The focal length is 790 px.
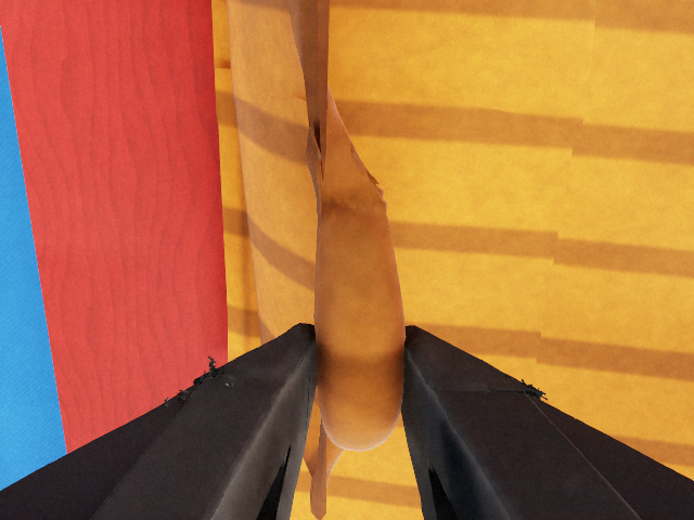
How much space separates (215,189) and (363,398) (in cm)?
8.8

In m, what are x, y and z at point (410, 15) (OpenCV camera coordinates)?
(0.013, -0.049, 0.158)

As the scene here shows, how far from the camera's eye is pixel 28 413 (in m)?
0.324

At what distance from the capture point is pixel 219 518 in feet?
0.229

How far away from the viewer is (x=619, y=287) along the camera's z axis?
177mm

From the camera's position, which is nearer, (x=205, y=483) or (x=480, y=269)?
(x=205, y=483)

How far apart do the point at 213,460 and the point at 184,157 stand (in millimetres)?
119

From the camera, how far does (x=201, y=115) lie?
0.179 metres

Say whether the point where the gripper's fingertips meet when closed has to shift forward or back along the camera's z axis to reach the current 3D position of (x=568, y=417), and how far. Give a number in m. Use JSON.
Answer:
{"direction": "back", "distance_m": 0.041}

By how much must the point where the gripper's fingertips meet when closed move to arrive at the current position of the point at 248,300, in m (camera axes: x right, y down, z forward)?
(-0.025, -0.005, 0.059)

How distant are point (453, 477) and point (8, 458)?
0.300 metres

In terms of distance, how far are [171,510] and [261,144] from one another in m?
0.093

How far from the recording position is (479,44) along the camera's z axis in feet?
0.520

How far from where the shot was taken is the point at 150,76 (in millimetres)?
177

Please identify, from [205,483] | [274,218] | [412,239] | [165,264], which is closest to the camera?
[205,483]

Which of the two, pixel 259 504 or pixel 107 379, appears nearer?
pixel 259 504

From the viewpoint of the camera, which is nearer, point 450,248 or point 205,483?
point 205,483

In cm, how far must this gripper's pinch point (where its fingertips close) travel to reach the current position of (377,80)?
6.3

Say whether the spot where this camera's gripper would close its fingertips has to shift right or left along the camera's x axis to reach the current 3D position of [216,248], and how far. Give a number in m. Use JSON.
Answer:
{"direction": "left", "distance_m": 0.033}

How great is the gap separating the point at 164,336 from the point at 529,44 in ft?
0.381

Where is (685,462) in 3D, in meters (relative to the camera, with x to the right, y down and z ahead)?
(0.083, 0.050, 0.194)

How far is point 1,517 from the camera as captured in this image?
65 millimetres

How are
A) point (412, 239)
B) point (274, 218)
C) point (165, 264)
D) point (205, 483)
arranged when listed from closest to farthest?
point (205, 483), point (274, 218), point (412, 239), point (165, 264)

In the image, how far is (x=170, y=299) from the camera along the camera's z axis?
202 millimetres

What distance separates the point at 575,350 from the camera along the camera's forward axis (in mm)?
186

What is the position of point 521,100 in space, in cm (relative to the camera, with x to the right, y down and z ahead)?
(3.6, -3.3, 16.2)
